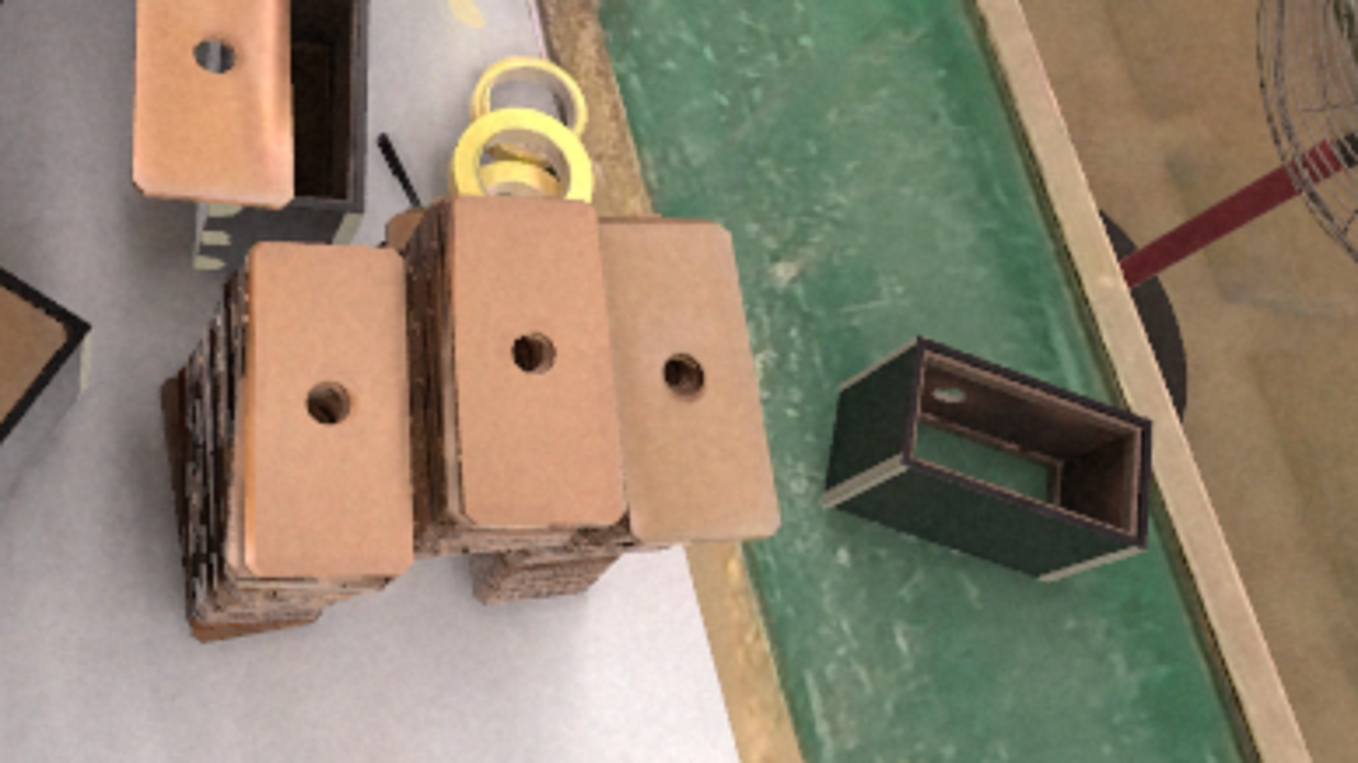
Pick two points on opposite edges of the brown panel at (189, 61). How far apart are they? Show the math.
Physical span ~ 9.3 cm
Endpoints: (133, 61), (289, 61)
Span in pixels = 289 - 133 = 156 px
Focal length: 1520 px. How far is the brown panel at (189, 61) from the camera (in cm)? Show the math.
Distance = focal length * physical span / span in pixels = 1520 * 9.3 / 156 = 90.6 cm
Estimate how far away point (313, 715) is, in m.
1.063
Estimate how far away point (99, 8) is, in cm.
123.3
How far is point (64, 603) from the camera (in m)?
1.046
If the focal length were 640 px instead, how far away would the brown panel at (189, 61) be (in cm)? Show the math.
Distance = focal length * physical span / span in pixels = 640 * 9.3 / 156 = 38.2 cm
